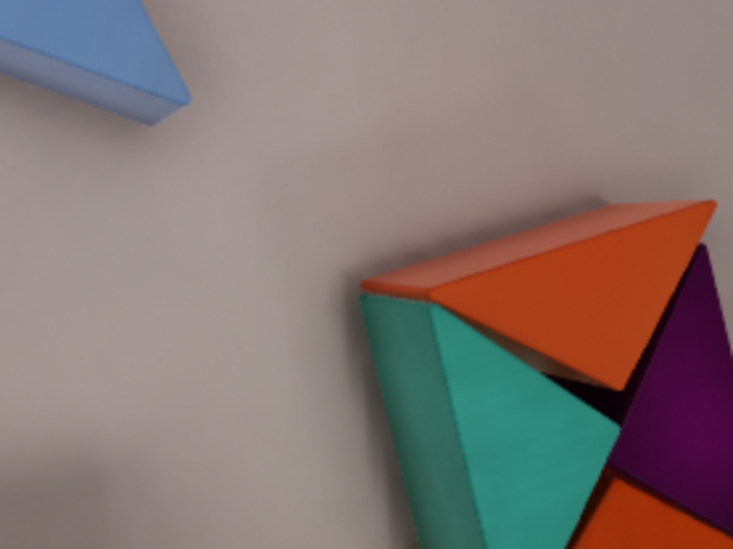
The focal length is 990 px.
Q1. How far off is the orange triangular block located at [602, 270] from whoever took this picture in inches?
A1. Approx. 6.2 inches

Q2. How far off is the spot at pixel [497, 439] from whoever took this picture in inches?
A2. Approx. 5.9 inches

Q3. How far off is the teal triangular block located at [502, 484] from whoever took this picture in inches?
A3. Approx. 6.0 inches

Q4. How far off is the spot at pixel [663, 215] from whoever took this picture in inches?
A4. Approx. 6.4 inches

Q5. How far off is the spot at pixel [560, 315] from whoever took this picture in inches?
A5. Approx. 6.1 inches

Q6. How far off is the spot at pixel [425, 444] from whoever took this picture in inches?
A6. Approx. 6.4 inches

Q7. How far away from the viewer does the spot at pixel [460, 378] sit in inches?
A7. Approx. 5.8 inches

